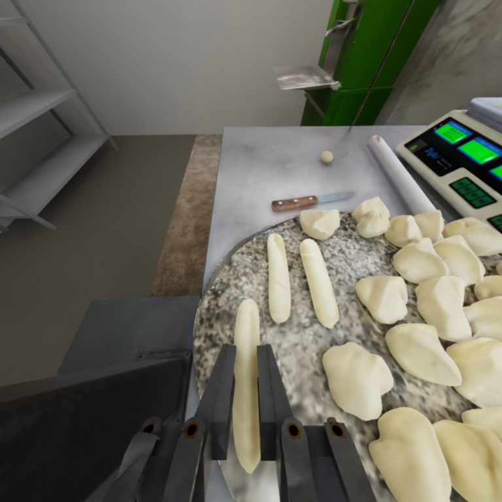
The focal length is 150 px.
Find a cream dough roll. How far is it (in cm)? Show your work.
Location: (310, 259)
Edge pixels: (308, 238), (331, 328)
Size in the image = sqrt((331 - 308)^2 + (328 - 238)^2) = 93 px
Real size ≈ 11.3 cm
Distance = focal length * real size / size in the image = 150 * 11.3 / 93 = 18.2 cm
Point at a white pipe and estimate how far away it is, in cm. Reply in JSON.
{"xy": [401, 178], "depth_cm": 31.9}
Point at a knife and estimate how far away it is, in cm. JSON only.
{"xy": [283, 203], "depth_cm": 29.1}
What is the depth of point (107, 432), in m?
0.232
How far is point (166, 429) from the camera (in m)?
0.071
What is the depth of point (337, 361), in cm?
14.3
